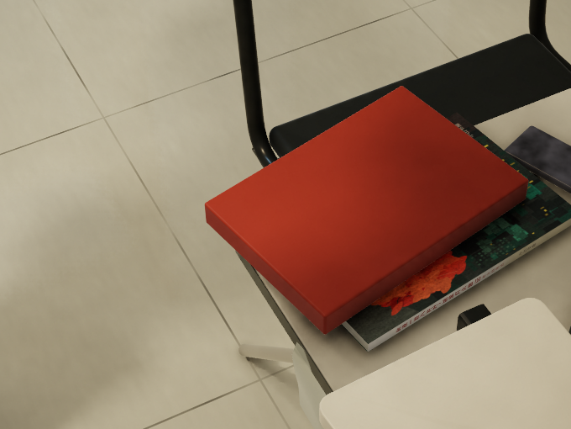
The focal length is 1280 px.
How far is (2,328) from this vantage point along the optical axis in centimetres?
186.3

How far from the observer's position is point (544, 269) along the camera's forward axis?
988 mm

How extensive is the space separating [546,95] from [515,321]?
798mm

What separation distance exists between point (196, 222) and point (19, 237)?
10.89 inches

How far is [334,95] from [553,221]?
1201 millimetres

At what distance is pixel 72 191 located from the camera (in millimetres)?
2045

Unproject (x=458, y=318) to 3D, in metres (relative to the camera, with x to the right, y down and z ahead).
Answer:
(0.101, 0.060, 0.751)

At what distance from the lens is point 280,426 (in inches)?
68.60

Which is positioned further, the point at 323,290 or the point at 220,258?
the point at 220,258

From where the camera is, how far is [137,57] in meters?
2.26

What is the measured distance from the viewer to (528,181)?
103.4 centimetres

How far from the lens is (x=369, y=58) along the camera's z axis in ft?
7.36

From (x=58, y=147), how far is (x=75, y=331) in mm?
385

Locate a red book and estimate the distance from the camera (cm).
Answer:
(330, 243), 96.2 cm

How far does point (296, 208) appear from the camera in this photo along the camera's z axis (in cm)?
98.7

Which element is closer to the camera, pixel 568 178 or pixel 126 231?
pixel 568 178

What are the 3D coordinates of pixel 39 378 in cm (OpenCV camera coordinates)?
(-34.7, 23.1, 180.3)

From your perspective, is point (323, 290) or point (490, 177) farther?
point (490, 177)
